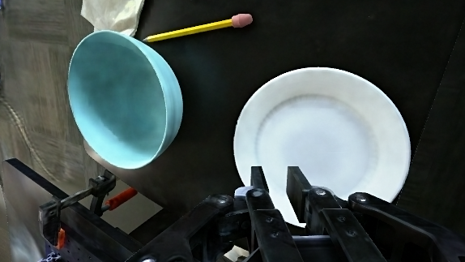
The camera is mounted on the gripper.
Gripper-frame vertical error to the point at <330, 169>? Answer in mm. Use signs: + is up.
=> -37
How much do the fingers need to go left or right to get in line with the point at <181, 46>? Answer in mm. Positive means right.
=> -95
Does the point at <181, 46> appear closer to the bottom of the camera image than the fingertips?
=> no
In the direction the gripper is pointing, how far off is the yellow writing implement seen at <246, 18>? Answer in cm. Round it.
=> 14
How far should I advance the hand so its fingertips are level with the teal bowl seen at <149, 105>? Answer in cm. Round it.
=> 21
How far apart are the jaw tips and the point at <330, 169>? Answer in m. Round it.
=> 0.14
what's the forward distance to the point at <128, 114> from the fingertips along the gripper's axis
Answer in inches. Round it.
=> 9
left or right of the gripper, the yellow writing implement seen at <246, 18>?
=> left
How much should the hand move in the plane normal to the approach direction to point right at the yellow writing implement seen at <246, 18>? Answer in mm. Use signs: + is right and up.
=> [-13, 125]
